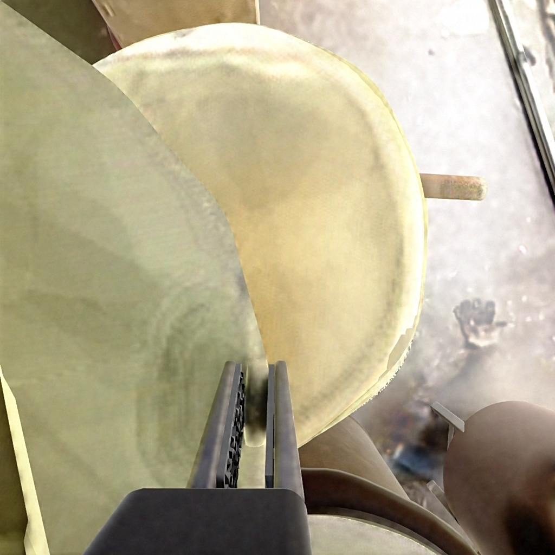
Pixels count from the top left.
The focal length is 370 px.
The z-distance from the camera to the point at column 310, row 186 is 326 millimeters.
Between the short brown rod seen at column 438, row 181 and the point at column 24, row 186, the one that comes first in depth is the point at column 24, row 186.
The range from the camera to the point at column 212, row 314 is 160 millimeters.
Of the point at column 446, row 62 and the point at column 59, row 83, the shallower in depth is the point at column 59, row 83.
